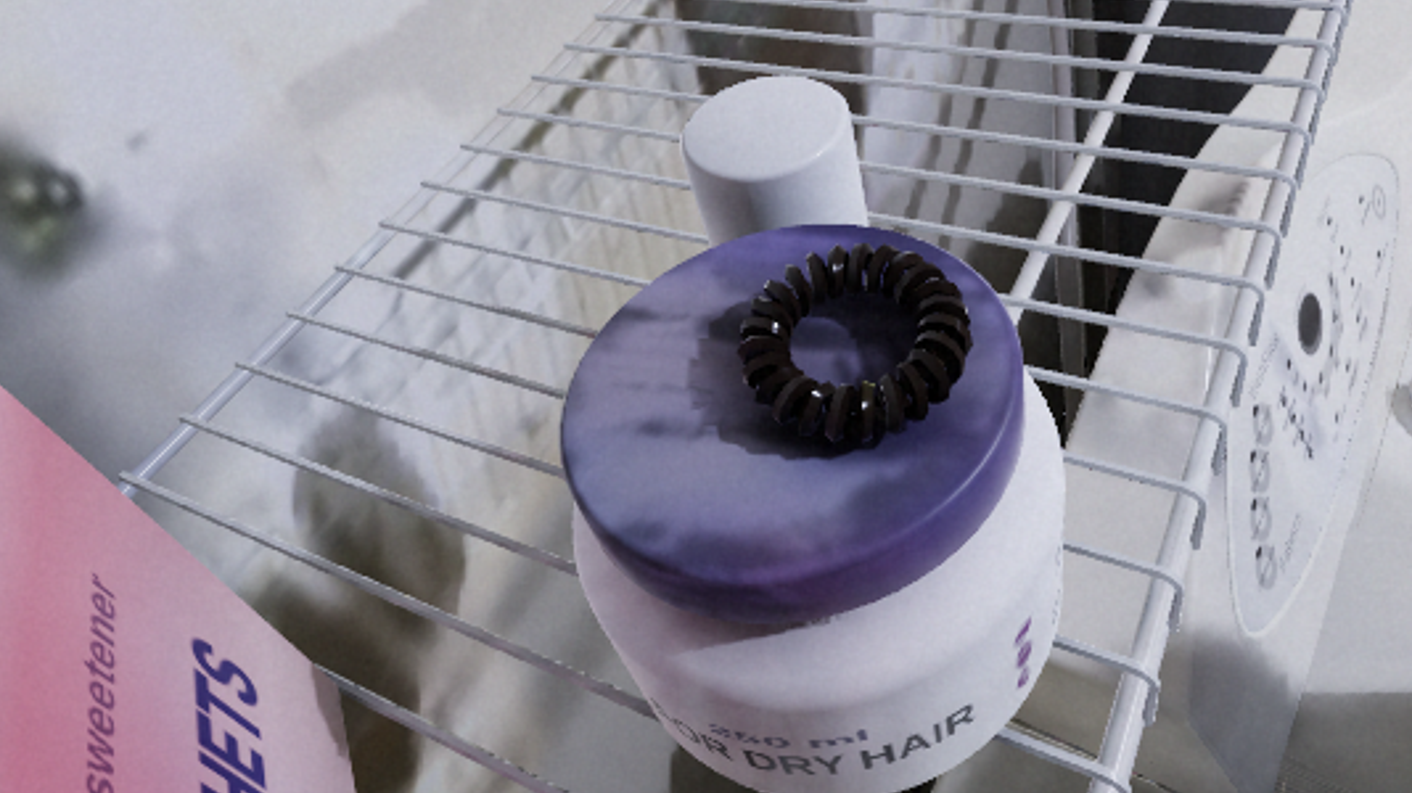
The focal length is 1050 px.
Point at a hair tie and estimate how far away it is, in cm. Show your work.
Position in the image: (926, 366)
Edge pixels: (743, 342), (972, 342)
Size in pixels = 972 - 743 = 229 px
Physical size ≈ 4.1 cm
Depth = focal length × physical size / size in pixels = 1050 × 4.1 / 229 = 18.8 cm
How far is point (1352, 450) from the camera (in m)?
0.596
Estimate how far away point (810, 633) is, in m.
0.184
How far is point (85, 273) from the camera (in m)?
0.321
